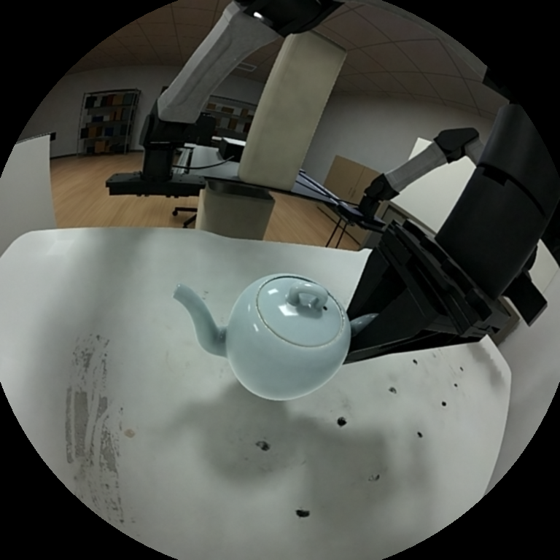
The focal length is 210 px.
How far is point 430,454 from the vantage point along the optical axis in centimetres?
12.6

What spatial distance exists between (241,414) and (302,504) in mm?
92

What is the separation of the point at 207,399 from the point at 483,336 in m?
0.21

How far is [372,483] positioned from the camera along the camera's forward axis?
104 millimetres

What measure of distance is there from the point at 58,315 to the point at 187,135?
0.32 metres

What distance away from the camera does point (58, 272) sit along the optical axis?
15.2 centimetres

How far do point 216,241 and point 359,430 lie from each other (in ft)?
1.04

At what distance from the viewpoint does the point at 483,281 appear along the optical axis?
0.07m

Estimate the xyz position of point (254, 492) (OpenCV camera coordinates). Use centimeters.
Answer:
(-1.8, 15.0, 8.8)

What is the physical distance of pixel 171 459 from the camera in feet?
0.29

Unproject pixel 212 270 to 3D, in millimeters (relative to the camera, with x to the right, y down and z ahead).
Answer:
(-88, -12, 259)

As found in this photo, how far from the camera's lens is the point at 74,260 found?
0.18m

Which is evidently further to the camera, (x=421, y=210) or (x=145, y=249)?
(x=421, y=210)

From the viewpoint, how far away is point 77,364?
0.10 m

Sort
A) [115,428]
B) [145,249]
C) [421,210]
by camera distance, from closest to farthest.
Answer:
[115,428] < [145,249] < [421,210]

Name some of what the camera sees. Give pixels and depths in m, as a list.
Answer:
- pale blue teaware [301,313]: 0.093 m
- pale blue porcelain teapot [240,340]: 0.090 m

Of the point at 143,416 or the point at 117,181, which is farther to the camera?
the point at 117,181

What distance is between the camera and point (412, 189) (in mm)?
1405
